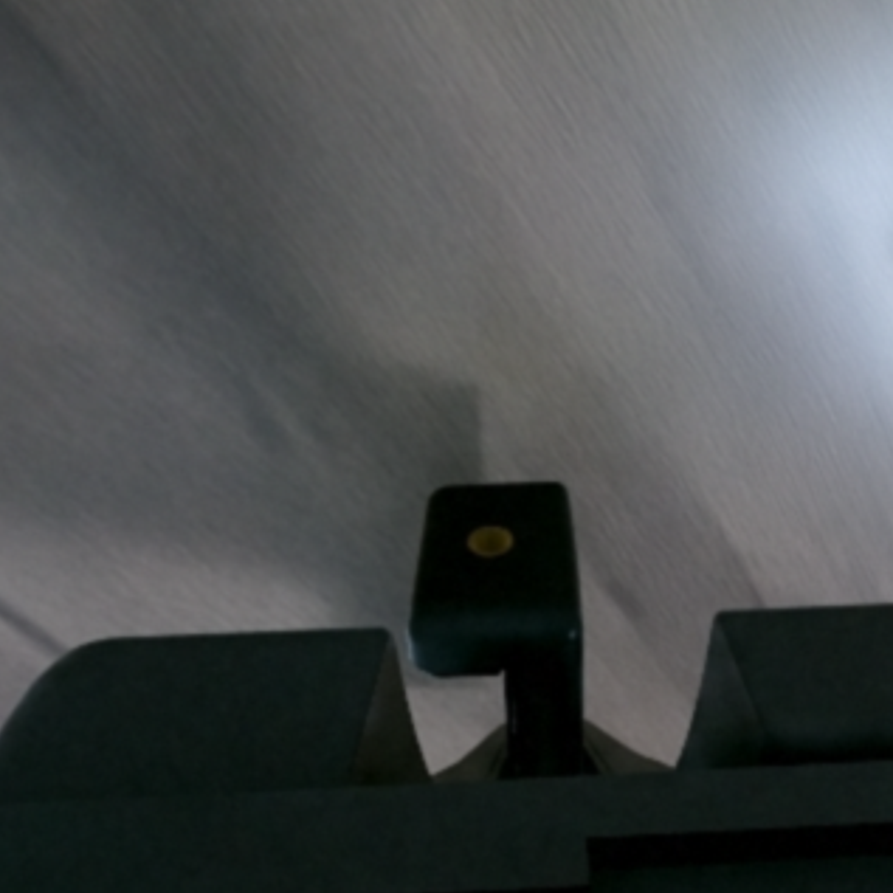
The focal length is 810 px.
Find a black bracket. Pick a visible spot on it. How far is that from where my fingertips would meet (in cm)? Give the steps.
Where the fingertips would meet: pixel (541, 741), depth ≈ 15.0 cm
Black bracket: pixel (494, 615), depth ≈ 10.9 cm
Forward = object depth - fingertip depth = 10.9 - 15.0 = -4.1 cm
Right of the fingertips ≈ -0.6 cm
Down from the fingertips ≈ -3.6 cm
Total distance = sqrt(forward^2 + right^2 + down^2) = sqrt((-4.1)^2 + (-0.6)^2 + (-3.6)^2) = 5.5 cm
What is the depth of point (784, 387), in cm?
15.9
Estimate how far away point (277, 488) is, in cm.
16.3
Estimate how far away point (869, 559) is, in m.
0.18
